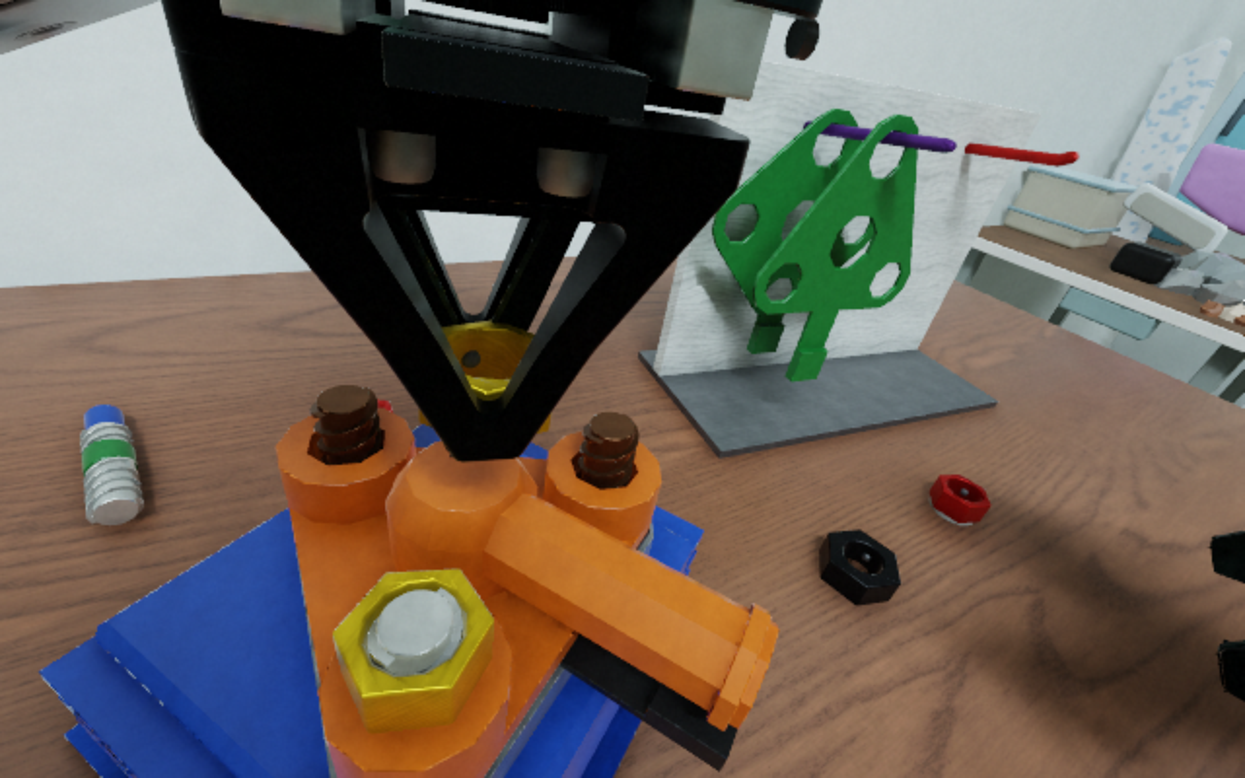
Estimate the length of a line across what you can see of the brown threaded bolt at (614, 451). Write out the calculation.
Real size ~ 2.0 cm
Endpoints: (580, 445), (635, 456)
Size in the image = sqrt((635 - 580)**2 + (456 - 445)**2) = 56 px
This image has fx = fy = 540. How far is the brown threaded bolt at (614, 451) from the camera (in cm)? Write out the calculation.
Depth = focal length * real size / size in the image = 540 * 2.0 / 56 = 19.3 cm
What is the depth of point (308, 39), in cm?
5.4
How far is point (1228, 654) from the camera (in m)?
0.172
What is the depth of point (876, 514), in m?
0.354
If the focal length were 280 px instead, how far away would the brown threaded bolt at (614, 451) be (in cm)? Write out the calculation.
Depth = focal length * real size / size in the image = 280 * 2.0 / 56 = 10.0 cm
